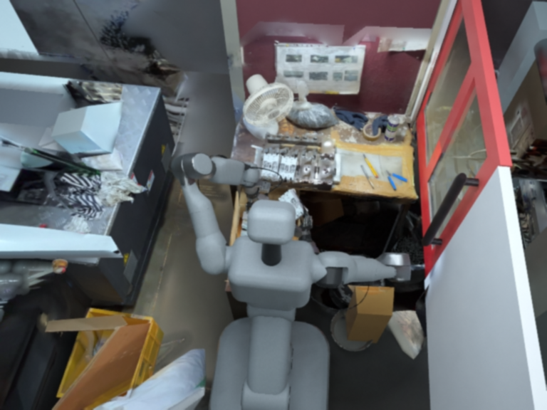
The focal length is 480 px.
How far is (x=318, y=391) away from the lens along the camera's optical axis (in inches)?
91.79

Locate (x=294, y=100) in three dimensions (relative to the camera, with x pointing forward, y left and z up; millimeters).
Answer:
(2599, -113, 562)

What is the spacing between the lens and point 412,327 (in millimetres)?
2709

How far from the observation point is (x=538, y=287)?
1827 mm

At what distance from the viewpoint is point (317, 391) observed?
7.652ft

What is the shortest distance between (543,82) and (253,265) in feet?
4.34

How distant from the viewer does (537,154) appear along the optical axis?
2037 millimetres

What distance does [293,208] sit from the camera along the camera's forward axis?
154.9 centimetres

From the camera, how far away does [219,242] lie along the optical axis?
1716 millimetres

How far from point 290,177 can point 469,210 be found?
0.91 meters

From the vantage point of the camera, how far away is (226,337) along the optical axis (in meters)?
2.48

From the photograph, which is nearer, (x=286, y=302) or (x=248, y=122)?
(x=286, y=302)

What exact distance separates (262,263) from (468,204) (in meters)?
0.74

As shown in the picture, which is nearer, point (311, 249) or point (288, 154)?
point (311, 249)

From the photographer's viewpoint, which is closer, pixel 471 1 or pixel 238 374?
pixel 471 1

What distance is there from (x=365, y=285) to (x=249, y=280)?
1.31 metres

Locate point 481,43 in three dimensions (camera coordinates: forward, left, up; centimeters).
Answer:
(170.2, -73.5, 57.2)
